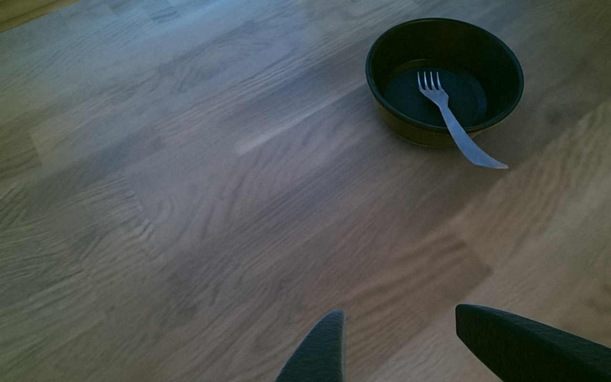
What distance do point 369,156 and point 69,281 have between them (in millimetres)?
255

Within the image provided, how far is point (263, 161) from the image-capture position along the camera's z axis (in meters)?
0.321

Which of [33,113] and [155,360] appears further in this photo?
[33,113]

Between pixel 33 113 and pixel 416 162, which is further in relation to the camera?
pixel 33 113

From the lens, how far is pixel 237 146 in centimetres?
32.9

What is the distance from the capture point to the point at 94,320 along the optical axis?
26.3 cm

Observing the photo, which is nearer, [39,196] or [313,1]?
[39,196]

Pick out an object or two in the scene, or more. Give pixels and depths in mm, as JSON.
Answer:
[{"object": "silver utensil", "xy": [455, 132], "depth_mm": 266}]

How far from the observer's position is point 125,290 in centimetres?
27.2

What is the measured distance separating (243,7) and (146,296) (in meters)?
0.323

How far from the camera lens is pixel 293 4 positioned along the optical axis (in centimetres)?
41.8

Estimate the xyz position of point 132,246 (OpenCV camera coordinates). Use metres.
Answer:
(-0.134, 0.043, 0.288)

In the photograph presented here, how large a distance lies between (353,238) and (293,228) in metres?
0.047

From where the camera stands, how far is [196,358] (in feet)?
0.817

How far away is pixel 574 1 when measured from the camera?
1.330 ft

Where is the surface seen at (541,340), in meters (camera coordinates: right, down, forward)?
(0.063, 0.040, 0.100)

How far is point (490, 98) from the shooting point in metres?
0.327

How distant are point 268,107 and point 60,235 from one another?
0.205 m
